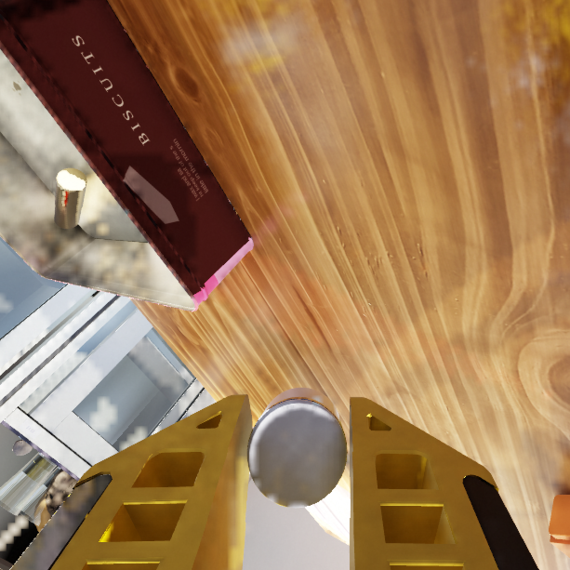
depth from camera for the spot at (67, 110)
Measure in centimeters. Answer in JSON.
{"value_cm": 21.2}

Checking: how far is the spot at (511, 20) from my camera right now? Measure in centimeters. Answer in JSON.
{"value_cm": 12.2}

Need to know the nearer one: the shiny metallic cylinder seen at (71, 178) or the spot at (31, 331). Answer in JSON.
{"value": "shiny metallic cylinder seen at (71, 178)"}

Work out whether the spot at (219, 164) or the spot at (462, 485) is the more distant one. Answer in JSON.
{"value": "spot at (219, 164)"}

